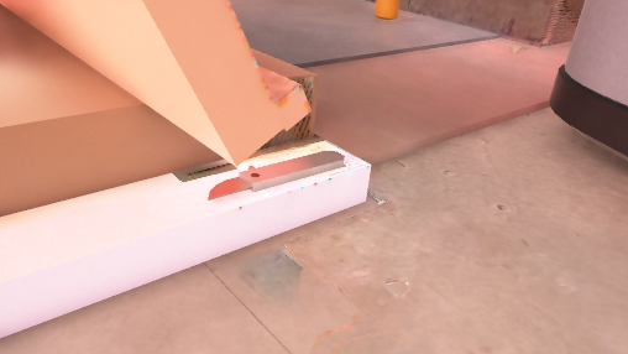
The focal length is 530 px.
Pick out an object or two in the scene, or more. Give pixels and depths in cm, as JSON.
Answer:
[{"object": "folding knife", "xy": [328, 164], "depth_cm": 45.8}]

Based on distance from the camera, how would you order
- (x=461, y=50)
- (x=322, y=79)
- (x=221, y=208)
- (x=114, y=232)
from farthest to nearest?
1. (x=461, y=50)
2. (x=322, y=79)
3. (x=221, y=208)
4. (x=114, y=232)

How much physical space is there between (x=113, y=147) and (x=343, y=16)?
924mm

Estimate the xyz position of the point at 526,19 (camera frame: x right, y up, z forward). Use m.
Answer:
(0.461, 0.343, 1.155)

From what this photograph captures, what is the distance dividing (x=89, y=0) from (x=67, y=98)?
105 mm

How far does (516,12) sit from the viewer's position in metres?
1.168

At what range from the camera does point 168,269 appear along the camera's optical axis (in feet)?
1.234

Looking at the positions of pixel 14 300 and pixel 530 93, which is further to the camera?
pixel 530 93

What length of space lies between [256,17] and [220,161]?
732 millimetres

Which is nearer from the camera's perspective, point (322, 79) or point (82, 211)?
point (82, 211)

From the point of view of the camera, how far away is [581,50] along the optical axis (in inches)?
23.51

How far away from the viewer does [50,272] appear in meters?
0.317

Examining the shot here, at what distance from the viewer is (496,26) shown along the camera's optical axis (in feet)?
3.968

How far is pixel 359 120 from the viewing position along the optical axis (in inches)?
25.76

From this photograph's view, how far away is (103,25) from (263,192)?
16.7 cm

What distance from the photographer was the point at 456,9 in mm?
1272

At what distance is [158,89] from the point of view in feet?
1.078

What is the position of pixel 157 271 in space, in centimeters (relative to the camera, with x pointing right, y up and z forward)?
(-10.9, -6.6, 37.0)
